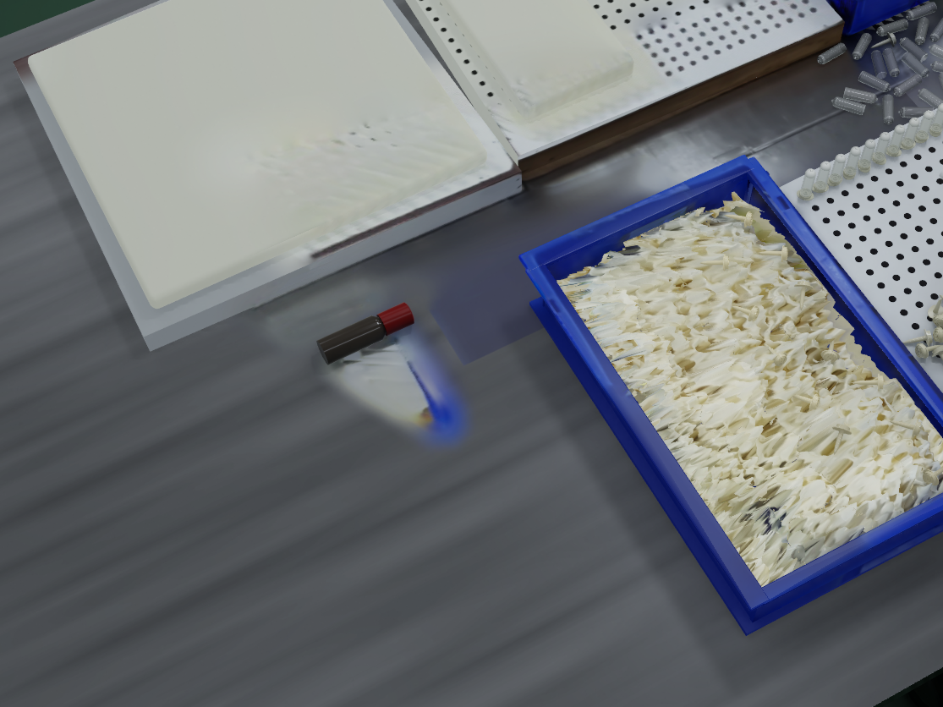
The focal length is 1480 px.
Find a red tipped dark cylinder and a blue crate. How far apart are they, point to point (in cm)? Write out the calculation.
Red tipped dark cylinder: pixel (341, 340), depth: about 194.1 cm
Blue crate: pixel (625, 418), depth: about 179.1 cm
Difference across the image: about 37.3 cm
Depth difference = 194.1 - 179.1 = 15.0 cm
Total distance = sqrt(difference across the image^2 + depth difference^2) = sqrt(37.3^2 + 15.0^2) = 40.2 cm
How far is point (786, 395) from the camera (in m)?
1.83
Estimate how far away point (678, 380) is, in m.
1.85
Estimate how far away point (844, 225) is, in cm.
198.5
